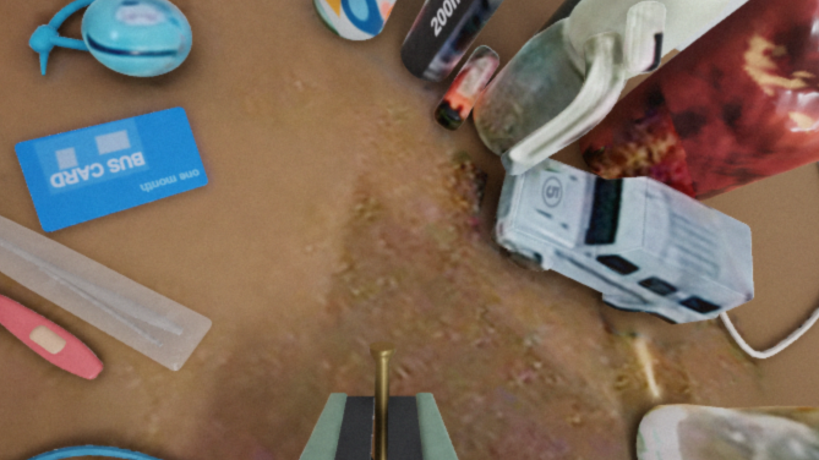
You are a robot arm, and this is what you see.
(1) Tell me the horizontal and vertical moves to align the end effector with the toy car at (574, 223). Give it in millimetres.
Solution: 121 mm right, then 40 mm up.
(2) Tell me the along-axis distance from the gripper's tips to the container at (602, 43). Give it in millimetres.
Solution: About 106 mm.
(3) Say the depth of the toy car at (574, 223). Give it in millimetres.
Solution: About 304 mm.
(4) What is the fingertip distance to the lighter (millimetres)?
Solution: About 287 mm.
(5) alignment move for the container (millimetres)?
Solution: 104 mm right, then 134 mm up.
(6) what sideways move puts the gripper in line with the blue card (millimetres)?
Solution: 148 mm left.
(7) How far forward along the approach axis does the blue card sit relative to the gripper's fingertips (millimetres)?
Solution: About 144 mm.
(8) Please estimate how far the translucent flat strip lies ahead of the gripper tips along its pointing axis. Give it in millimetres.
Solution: About 111 mm.
